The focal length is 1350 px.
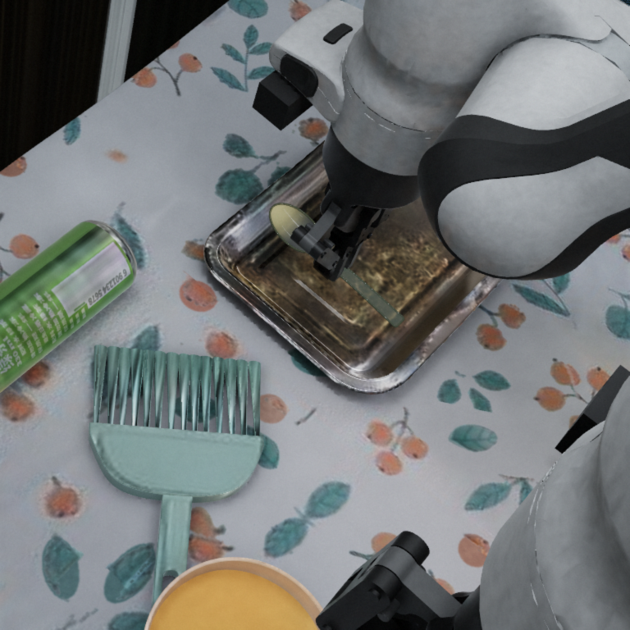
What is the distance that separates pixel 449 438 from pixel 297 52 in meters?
0.31

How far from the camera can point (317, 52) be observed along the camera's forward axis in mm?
834

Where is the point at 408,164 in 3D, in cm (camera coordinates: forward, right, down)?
(82.8, 5.7, -9.2)

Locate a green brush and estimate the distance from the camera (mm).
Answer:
(201, 471), 903 mm

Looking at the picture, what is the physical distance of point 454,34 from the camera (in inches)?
28.75

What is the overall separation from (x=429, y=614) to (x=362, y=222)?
492mm

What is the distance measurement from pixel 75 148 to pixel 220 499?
1.013 ft

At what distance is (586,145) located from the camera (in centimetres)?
64.8

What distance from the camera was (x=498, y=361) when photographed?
3.348ft

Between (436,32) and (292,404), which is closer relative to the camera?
(436,32)

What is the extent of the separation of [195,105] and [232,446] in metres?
0.31

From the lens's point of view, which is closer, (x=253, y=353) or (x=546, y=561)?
(x=546, y=561)

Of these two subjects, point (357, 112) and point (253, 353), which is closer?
point (357, 112)

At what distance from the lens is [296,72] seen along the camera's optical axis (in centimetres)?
84.3

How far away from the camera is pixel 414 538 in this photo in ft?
1.50

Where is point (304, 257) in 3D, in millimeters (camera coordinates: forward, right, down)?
(1028, -8, -43)

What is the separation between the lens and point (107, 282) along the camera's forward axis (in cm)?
92.7

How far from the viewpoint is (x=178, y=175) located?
1.04 meters

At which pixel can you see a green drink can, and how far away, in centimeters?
(77,267), 91.3 centimeters
